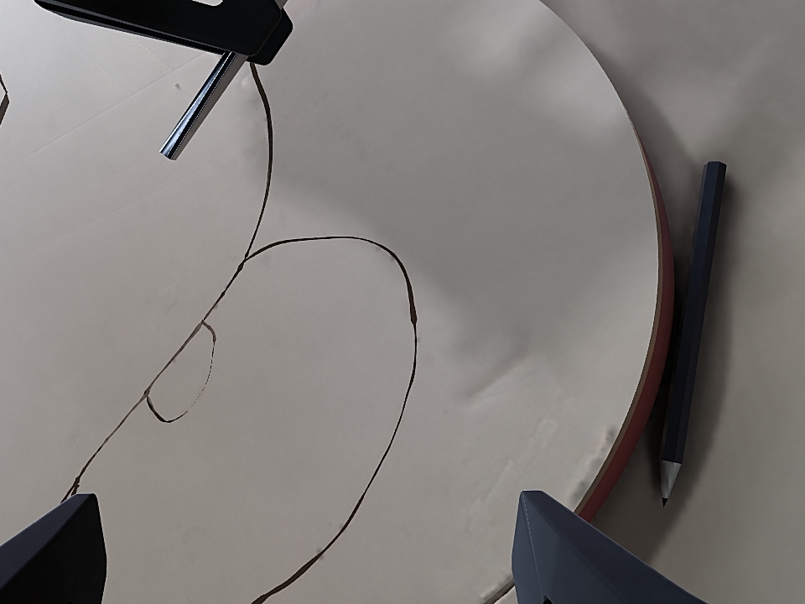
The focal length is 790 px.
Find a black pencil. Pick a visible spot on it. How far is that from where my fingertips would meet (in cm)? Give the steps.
Where the fingertips would meet: pixel (308, 526), depth ≈ 11.3 cm
Black pencil: pixel (675, 439), depth ≈ 25.0 cm
Forward = object depth − fingertip depth = 25.0 − 11.3 = 13.7 cm
Right of the fingertips ≈ 11.6 cm
Down from the fingertips ≈ 1.2 cm
Straight-line distance = √(forward² + right² + down²) = √(13.7² + 11.6² + 1.2²) = 18.0 cm
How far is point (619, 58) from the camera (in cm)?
29.7
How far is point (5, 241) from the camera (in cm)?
46.2
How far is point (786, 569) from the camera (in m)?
0.230
